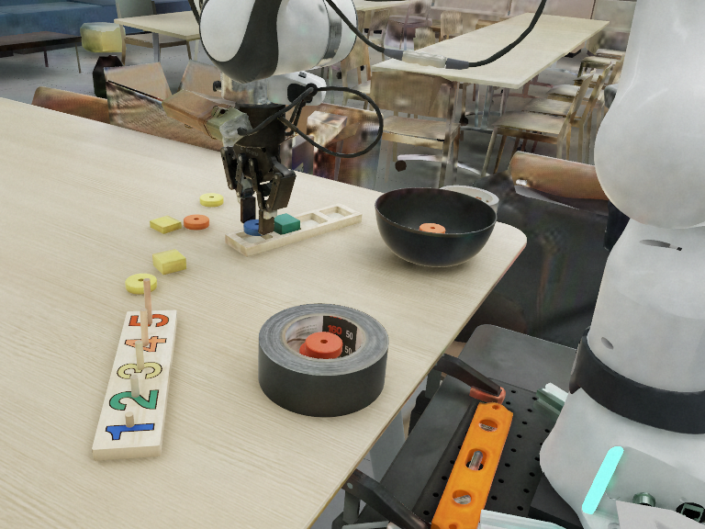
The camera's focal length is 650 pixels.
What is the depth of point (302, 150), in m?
1.533
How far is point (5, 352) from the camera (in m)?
0.659
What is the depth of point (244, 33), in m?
0.628
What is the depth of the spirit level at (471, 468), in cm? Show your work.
Actual size ≈ 3.9 cm
Edge pixels: (455, 462), (493, 477)
Size in pixels = √((493 - 455)² + (477 - 462)²) = 41 px
Distance from the camera = focal length × actual size / size in pixels = 650 × 3.9 / 41 = 61.8 cm
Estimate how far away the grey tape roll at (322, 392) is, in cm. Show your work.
Actual size ≈ 12.1 cm
Edge pixels: (258, 355), (386, 365)
Size in pixels = √((386 - 258)² + (365 - 355)²) = 128 px
Distance from the camera = focal length × actual size / size in pixels = 650 × 12.1 / 128 = 61.4 cm
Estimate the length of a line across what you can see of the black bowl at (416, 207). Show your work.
Actual size ≈ 15.4 cm
Edge pixels: (376, 220), (490, 234)
Size in pixels = √((490 - 376)² + (234 - 220)²) = 115 px
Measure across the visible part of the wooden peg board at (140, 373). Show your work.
Actual size ≈ 5.8 cm
Edge pixels: (113, 367), (169, 381)
Size in pixels = √((169 - 113)² + (381 - 367)²) = 58 px
